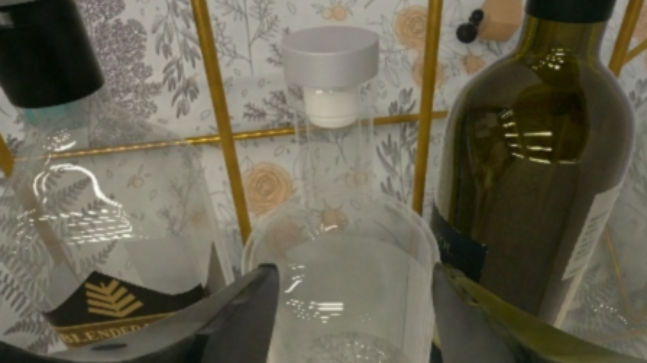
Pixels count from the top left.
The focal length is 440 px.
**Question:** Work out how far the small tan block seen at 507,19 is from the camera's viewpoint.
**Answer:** 344 mm

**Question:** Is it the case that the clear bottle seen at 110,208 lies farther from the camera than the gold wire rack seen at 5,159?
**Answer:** Nope

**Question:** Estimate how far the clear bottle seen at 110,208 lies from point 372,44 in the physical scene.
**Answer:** 101 mm

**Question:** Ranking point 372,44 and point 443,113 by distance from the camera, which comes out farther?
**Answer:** Point 443,113

